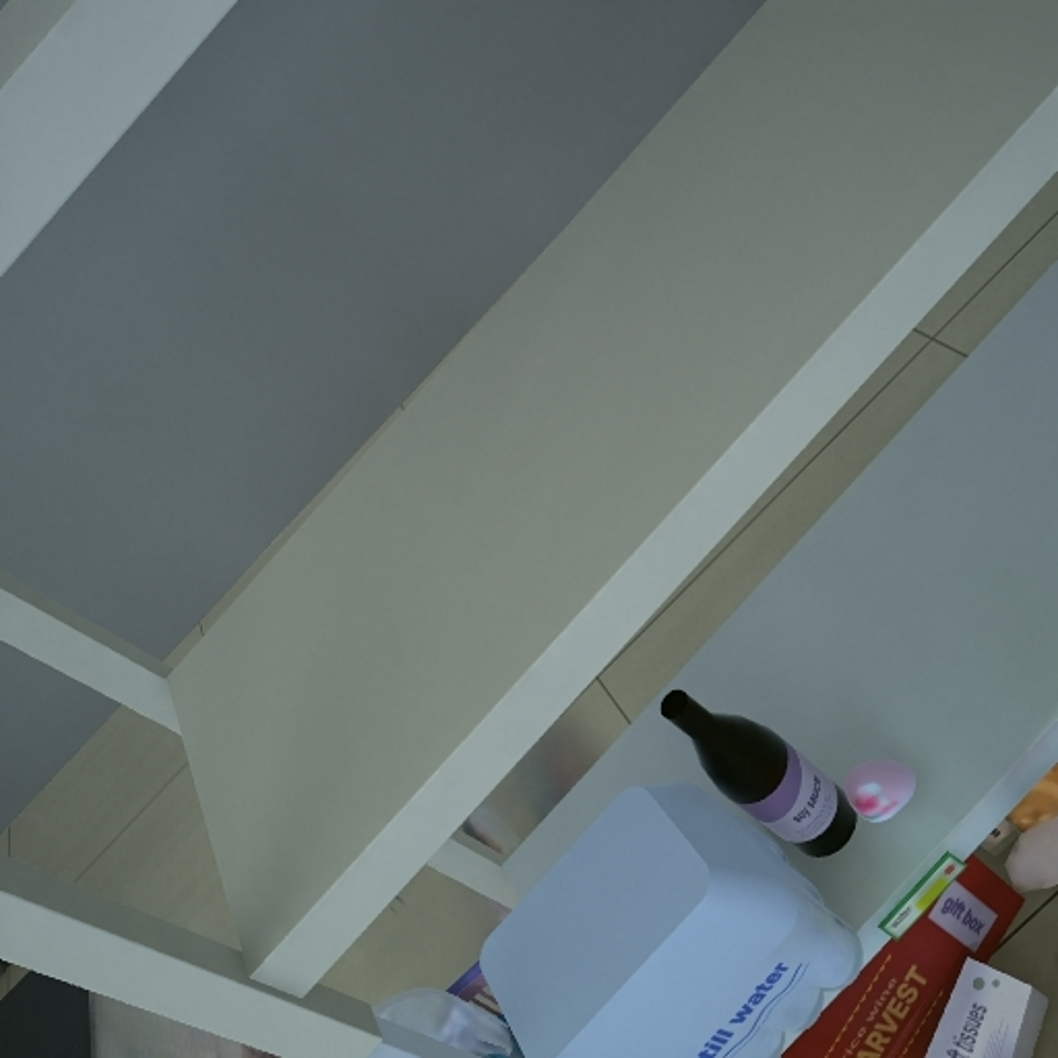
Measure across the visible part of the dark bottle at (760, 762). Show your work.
Real size: about 7.3 cm
Edge pixels: (731, 799), (782, 737)
Size in pixels = sqrt((782 - 731)^2 + (799 - 737)^2) = 80 px
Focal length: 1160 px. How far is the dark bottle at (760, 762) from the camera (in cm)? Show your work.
Distance from the camera = focal length * real size / size in pixels = 1160 * 7.3 / 80 = 105.8 cm
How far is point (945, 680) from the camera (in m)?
1.149
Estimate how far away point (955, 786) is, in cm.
108.3
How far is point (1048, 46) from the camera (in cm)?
77.8
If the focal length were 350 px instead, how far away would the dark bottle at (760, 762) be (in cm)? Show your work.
Distance from the camera = focal length * real size / size in pixels = 350 * 7.3 / 80 = 31.9 cm
